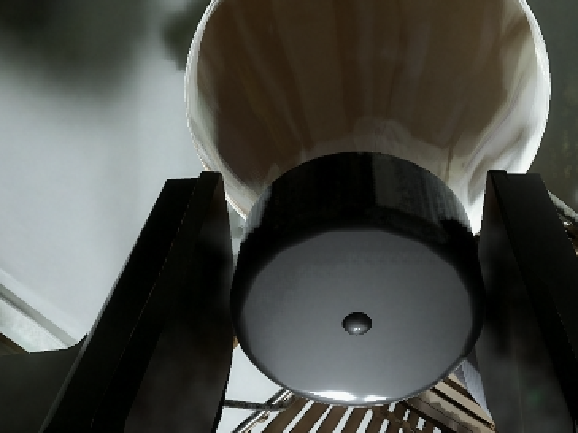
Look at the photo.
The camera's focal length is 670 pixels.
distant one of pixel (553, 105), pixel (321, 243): pixel (553, 105)
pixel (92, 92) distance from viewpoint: 371 mm
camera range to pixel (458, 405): 467 mm
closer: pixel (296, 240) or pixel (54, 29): pixel (296, 240)
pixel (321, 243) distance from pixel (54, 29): 324 mm
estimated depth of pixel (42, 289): 455 mm
